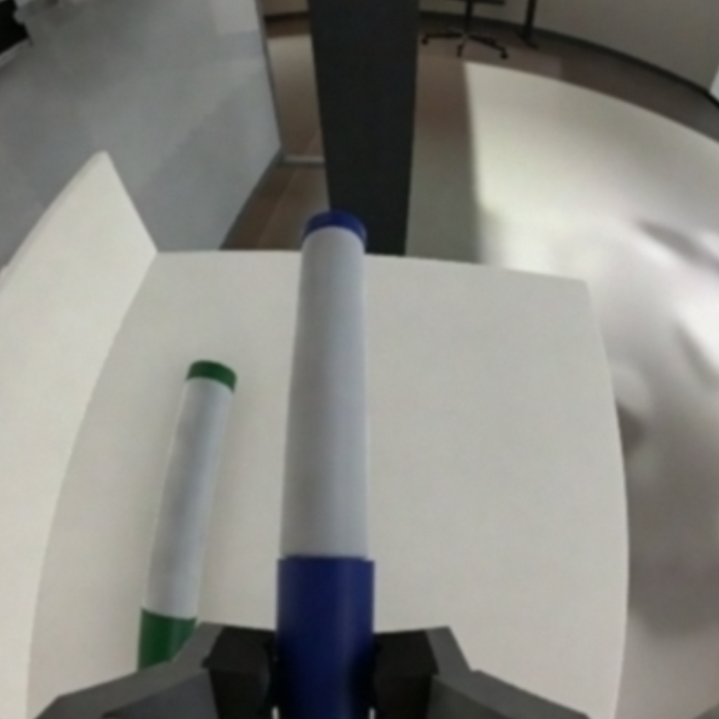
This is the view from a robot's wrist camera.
How far is the green-capped marker located at (199, 401) from the fingertips, broken down into sideways, up-down and forward-back?
0.046 meters to the left, 0.051 meters up, 0.061 meters forward
How big is the gap between the gripper tips and the blue-capped marker located at (317, 415)?
0.049 meters
